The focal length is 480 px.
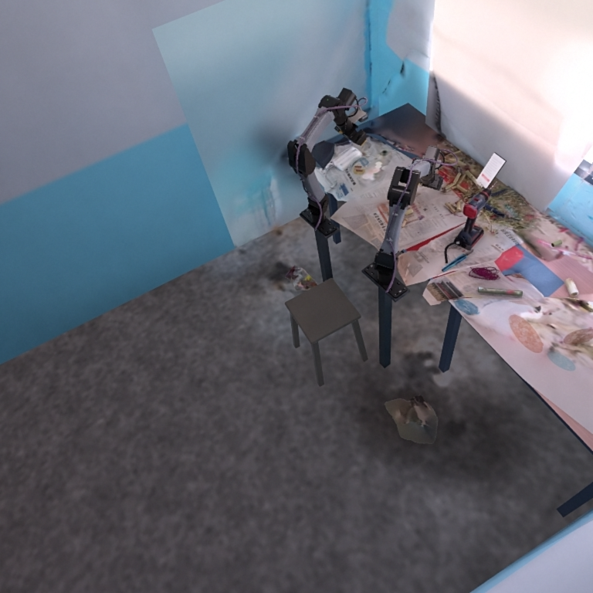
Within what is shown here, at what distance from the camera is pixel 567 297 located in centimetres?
182.6

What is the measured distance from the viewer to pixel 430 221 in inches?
84.57

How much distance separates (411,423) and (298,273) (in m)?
1.150

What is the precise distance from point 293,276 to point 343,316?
0.785 meters

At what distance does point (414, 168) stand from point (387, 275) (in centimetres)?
42.0

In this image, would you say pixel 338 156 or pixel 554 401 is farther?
pixel 338 156

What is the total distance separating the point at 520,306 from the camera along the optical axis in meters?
1.835

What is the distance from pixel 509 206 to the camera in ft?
6.966

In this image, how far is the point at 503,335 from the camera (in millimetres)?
1775

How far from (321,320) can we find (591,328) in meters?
1.102

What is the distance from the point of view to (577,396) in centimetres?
160.7

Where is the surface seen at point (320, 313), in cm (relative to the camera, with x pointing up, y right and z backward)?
(-8.1, 11.4, -232.0)

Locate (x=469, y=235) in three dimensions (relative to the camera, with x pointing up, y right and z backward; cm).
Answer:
(25.1, 71.9, -198.3)

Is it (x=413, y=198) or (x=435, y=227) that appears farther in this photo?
(x=435, y=227)

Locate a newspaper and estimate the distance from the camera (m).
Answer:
[412,272], 2.015 m

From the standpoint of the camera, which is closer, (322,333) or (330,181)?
(322,333)

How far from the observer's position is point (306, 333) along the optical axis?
2.263 meters

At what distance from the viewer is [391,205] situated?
5.860 feet
